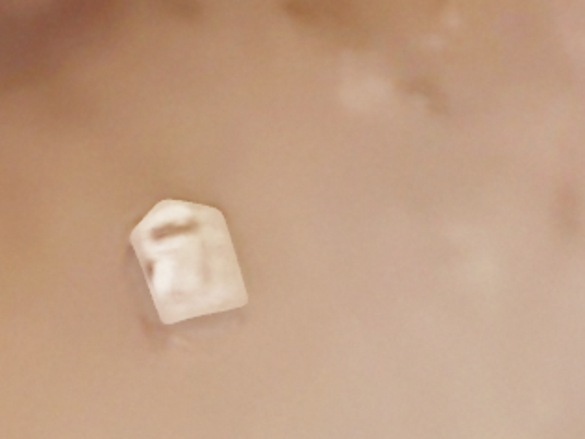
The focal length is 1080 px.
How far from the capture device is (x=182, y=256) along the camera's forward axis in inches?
14.88

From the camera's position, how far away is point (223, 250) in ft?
1.257

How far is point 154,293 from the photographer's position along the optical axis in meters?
0.373

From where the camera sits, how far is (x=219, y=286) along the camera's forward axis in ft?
1.236

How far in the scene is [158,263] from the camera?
14.85 inches

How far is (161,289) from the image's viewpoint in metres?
0.374

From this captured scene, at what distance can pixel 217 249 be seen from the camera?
1.256 ft

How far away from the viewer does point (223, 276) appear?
37.8 centimetres

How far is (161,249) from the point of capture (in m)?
0.380
